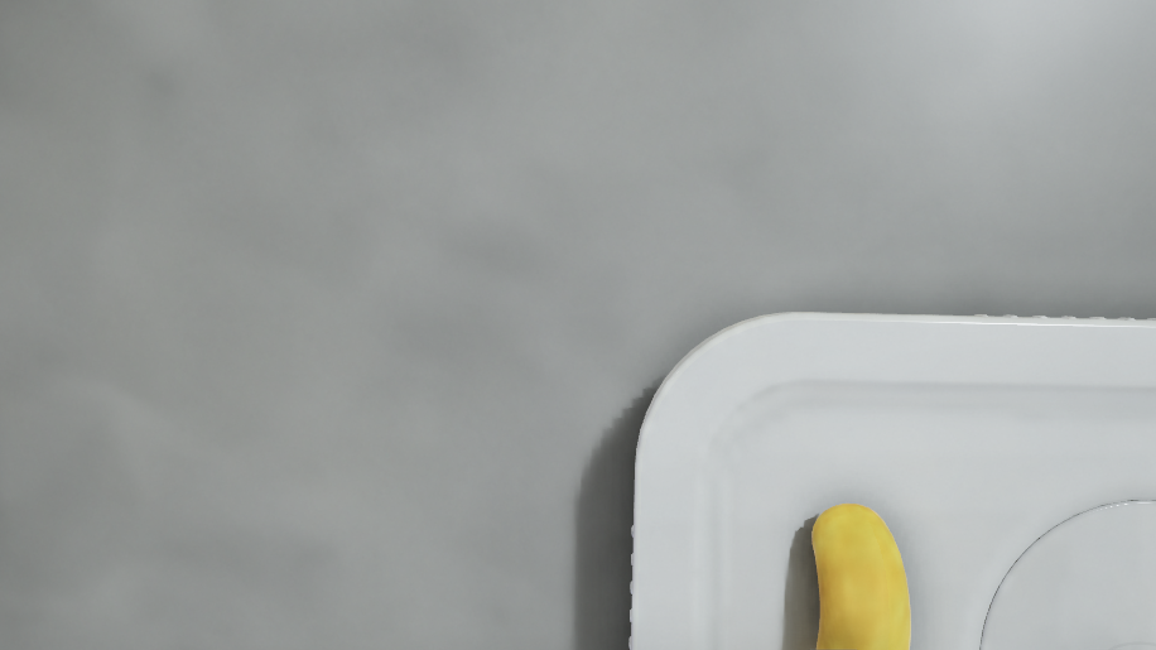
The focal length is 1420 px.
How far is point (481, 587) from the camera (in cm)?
25.3
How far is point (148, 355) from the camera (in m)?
0.247
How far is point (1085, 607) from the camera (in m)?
0.222
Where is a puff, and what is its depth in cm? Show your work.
Location: (843, 557)
Opposite edges: (820, 611), (909, 607)
Size in pixels = √((909 - 820)² + (611 - 607)²) = 89 px
Actual size ≈ 1.3 cm
Depth = focal length × actual size / size in pixels = 1420 × 1.3 / 89 = 20.7 cm
